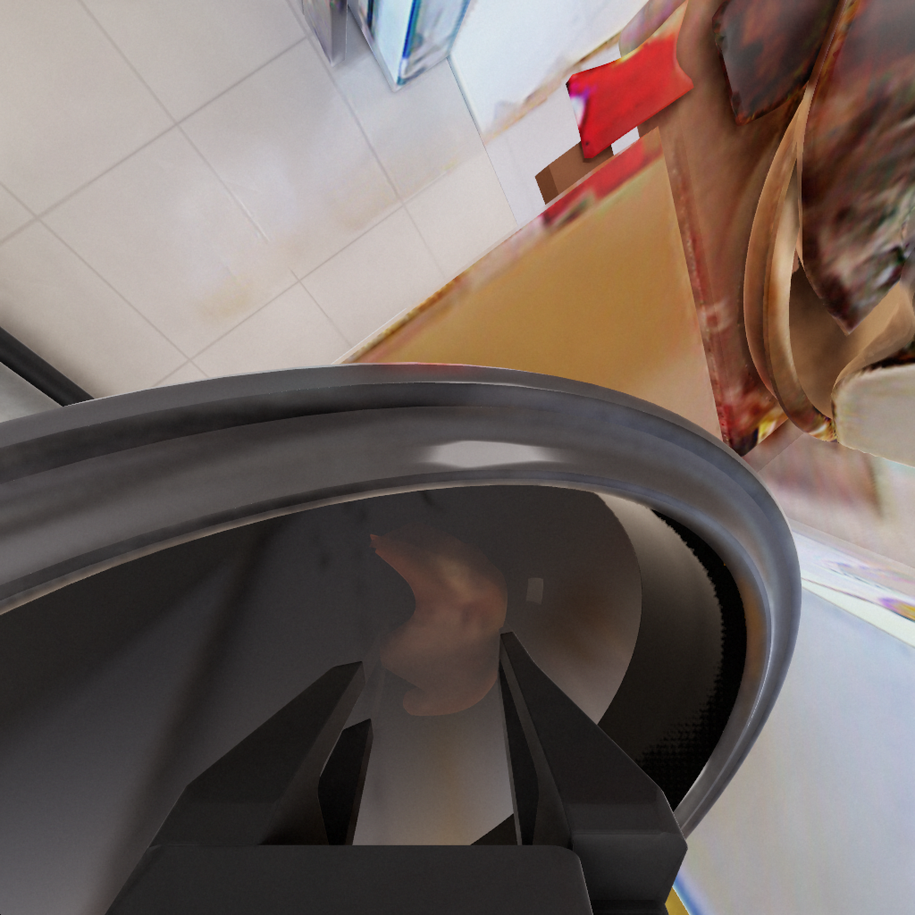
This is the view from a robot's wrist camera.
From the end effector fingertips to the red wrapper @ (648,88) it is 28.7cm.
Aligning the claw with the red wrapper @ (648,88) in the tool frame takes 10.7cm right and 23.8cm up.
